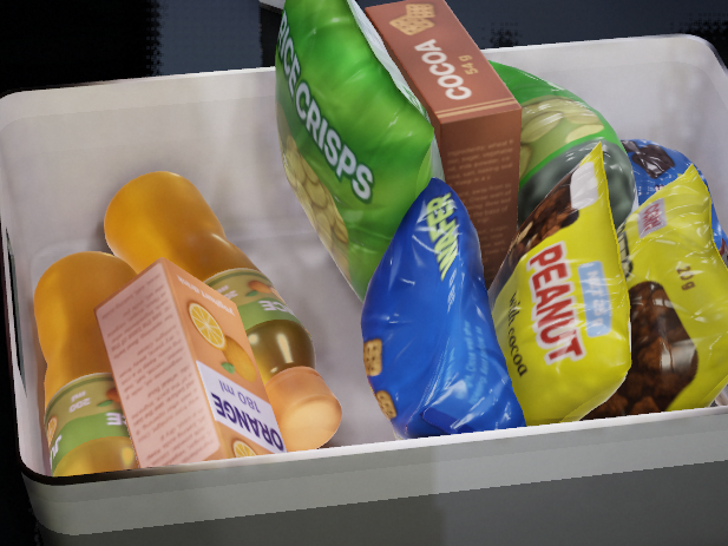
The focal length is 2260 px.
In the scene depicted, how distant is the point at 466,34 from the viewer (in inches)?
37.64

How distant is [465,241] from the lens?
0.881 metres

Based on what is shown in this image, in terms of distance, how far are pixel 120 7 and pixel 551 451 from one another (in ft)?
1.628

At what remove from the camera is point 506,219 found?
94.3 cm

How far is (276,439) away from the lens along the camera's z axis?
2.873ft

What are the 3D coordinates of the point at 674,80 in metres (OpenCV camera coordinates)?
(0.143, -0.089, 1.044)

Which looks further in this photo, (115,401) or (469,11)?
(469,11)

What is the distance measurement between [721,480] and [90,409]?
0.799ft

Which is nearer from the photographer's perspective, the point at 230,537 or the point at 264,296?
the point at 230,537

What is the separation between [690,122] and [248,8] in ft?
0.948

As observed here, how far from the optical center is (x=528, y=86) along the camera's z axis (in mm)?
999

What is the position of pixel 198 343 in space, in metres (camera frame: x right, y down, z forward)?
(-0.063, 0.027, 0.869)

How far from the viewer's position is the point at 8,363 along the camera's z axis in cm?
84.0

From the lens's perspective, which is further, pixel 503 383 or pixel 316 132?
pixel 316 132

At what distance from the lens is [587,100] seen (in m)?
1.043

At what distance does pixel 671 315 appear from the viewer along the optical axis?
862 mm

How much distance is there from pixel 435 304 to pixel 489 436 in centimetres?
7.1
